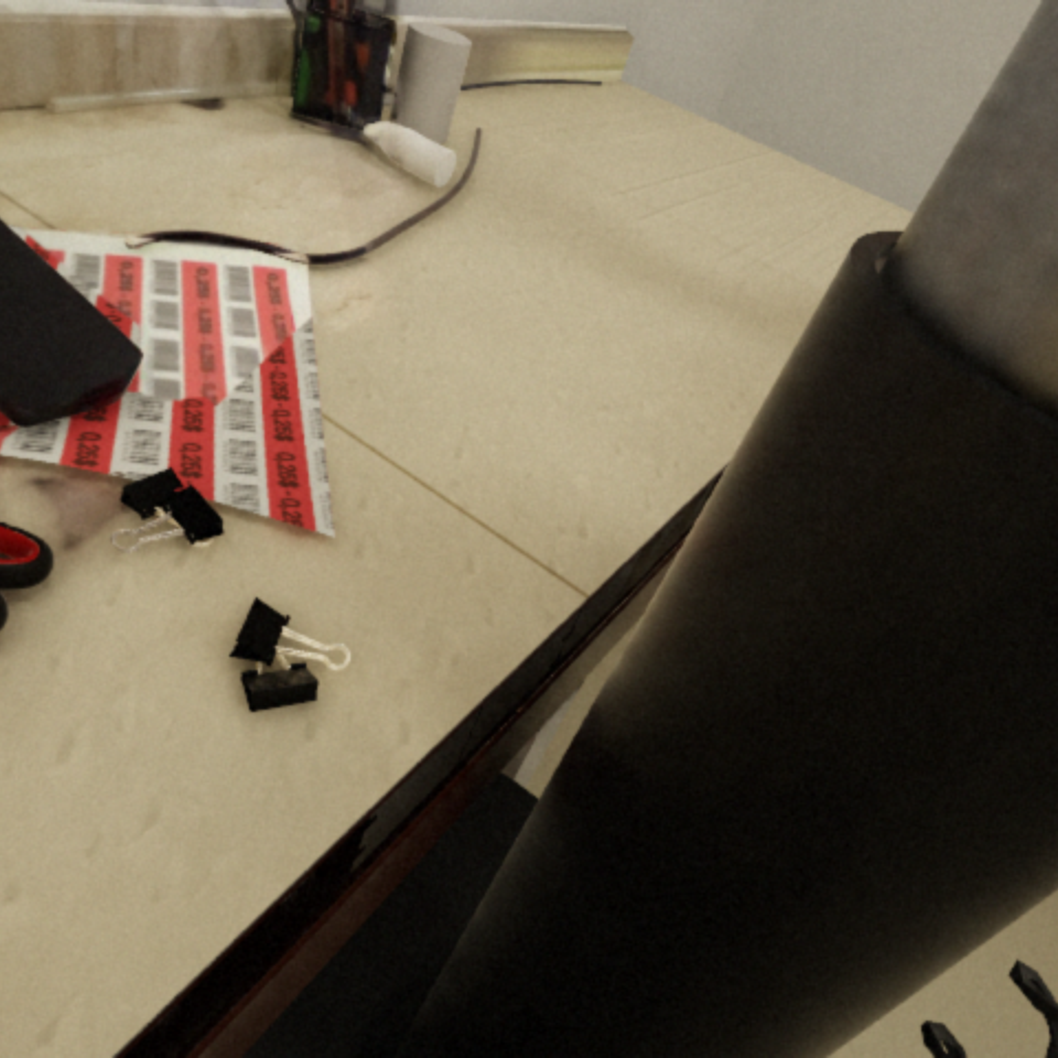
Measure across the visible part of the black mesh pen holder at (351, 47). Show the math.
Real size ≈ 8.5 cm
Opposite edges: (300, 57), (389, 75)
Size in pixels = √((389 - 300)² + (75 - 57)²) = 91 px
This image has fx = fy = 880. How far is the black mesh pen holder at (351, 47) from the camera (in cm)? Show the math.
Distance from the camera = focal length × real size / size in pixels = 880 × 8.5 / 91 = 82.2 cm
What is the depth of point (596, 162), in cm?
101.9
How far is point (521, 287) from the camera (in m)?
0.683
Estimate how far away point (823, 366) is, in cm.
22.8
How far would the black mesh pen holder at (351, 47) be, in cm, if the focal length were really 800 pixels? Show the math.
Distance from the camera = focal length × real size / size in pixels = 800 × 8.5 / 91 = 74.7 cm
